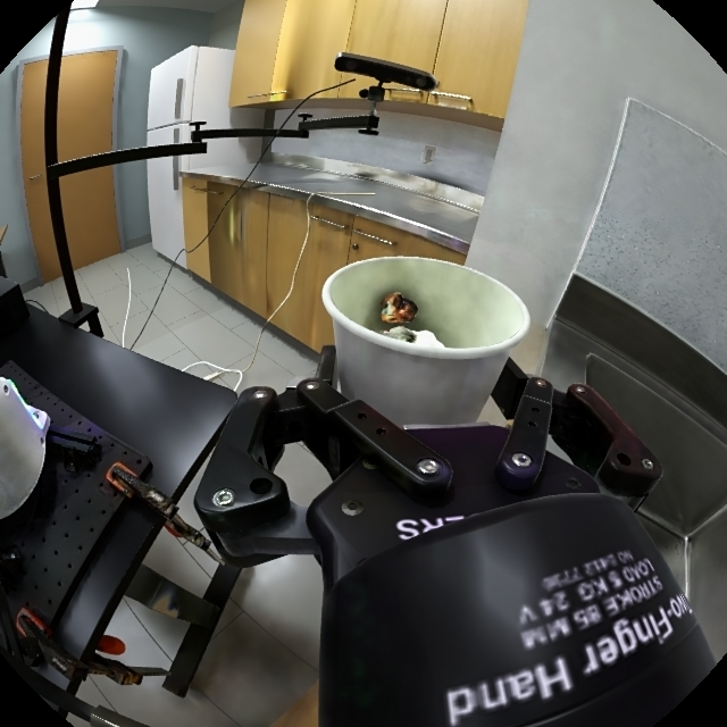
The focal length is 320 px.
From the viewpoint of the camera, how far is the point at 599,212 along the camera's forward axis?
408 mm

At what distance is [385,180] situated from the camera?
171.7 centimetres

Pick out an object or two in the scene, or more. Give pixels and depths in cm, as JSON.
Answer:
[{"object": "wooden cabinet", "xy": [241, 277], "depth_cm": 169.0}, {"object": "crumpled wrapper", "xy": [397, 310], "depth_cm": 16.1}]

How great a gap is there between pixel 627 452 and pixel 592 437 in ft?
0.073

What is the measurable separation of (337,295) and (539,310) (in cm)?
57.3

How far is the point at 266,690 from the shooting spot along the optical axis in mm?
527

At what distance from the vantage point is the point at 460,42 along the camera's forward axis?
0.766 meters

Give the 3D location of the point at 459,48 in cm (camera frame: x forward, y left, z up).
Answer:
(78.4, -38.0, 124.7)

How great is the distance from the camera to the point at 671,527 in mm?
429

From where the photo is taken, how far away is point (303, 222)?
123.8 cm

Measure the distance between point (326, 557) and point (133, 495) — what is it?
1.131 feet

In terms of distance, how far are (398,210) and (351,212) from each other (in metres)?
0.167

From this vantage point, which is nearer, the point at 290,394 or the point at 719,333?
the point at 290,394

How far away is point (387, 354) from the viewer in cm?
10.6

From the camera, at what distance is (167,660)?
20.13 inches

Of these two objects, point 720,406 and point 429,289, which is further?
point 720,406

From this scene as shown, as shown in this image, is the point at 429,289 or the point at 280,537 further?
the point at 429,289

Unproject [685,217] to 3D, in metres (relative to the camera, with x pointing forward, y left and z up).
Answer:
(0.303, -0.548, 0.248)
